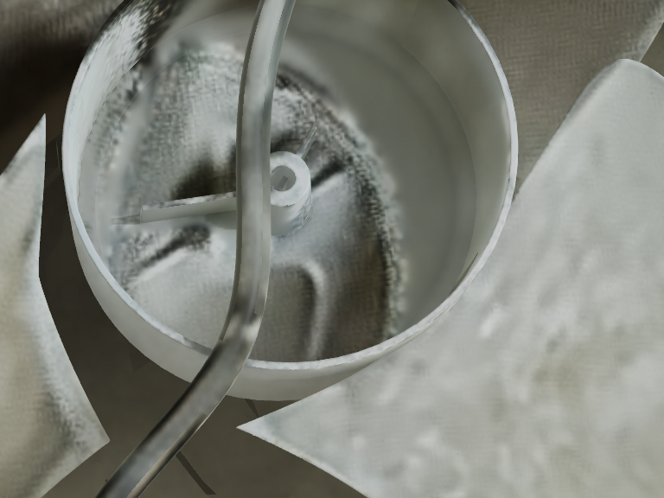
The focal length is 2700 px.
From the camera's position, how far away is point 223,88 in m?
1.057

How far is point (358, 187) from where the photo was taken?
1047 mm

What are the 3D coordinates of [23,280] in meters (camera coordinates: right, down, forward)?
(-0.113, 0.012, 0.986)

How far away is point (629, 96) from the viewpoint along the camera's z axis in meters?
1.026

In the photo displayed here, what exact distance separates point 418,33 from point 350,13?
3.2 cm

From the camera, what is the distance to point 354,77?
105.9 centimetres

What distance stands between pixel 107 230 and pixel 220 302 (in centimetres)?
5.2

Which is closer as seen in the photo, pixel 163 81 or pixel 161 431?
pixel 161 431

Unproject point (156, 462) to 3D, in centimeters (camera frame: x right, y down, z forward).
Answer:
(-6.1, 7.5, 94.3)

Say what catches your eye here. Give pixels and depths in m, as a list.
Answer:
- bent metal rod (256, 110): 0.965 m

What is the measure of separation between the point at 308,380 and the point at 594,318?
0.114m

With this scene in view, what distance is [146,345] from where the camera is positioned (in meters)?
1.002

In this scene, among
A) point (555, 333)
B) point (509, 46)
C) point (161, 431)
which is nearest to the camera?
point (161, 431)

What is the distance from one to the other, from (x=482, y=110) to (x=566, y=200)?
0.154ft

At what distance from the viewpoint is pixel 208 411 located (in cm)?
94.5

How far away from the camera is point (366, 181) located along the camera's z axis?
1048mm

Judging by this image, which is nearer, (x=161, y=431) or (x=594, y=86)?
(x=161, y=431)

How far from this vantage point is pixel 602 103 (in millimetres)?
1020
